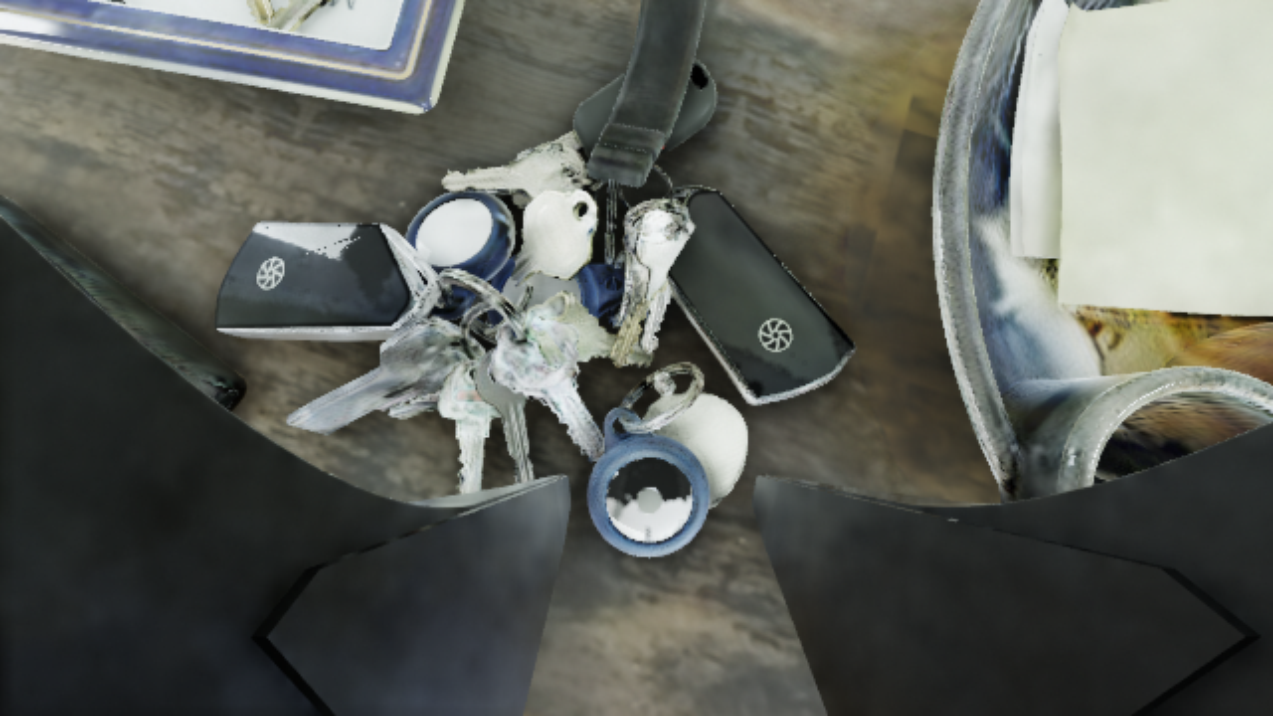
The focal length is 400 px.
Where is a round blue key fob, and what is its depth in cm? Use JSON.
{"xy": [673, 476], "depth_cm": 11.9}
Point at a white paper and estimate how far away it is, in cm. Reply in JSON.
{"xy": [1031, 207], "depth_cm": 12.6}
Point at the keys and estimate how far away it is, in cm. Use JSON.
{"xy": [788, 327], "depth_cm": 12.5}
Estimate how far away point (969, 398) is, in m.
0.096
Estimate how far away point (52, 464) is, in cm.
1.6
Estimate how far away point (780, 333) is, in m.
0.125
